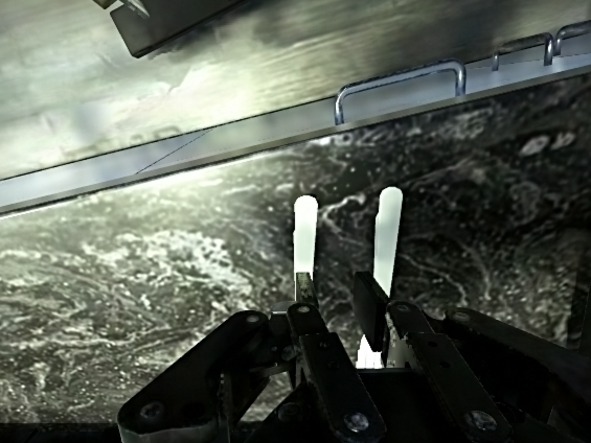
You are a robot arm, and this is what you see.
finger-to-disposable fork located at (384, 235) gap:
2.2 in.
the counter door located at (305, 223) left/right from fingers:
Left: 0.4 in.
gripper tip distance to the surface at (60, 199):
6.5 in.
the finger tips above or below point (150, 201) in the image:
Below.
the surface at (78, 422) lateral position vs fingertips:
Left: 7.3 in.
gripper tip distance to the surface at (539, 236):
5.5 in.
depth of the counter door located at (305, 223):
8.0 in.
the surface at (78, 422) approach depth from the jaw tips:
2.5 in.
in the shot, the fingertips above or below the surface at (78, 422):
Above.
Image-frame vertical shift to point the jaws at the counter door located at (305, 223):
Up.
